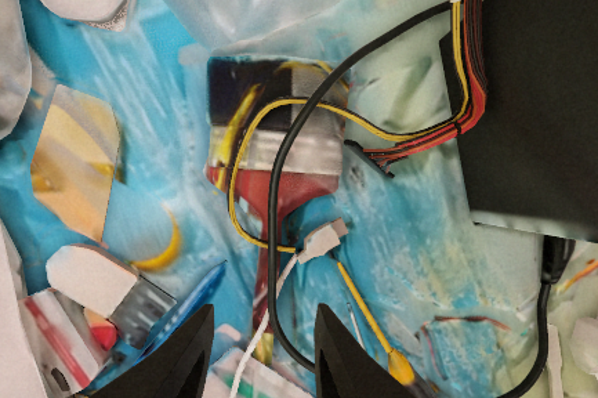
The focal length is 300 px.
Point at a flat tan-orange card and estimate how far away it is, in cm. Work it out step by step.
Position in the image: (69, 156)
Edges: (62, 222), (86, 94)
Span in the image = √((86 - 62)² + (222 - 94)²) = 130 px
True span ≈ 10.2 cm
Depth = focal length × true span / span in the image = 300 × 10.2 / 130 = 23.5 cm
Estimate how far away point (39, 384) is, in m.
0.221
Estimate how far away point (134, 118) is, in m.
0.239
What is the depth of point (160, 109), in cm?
23.9
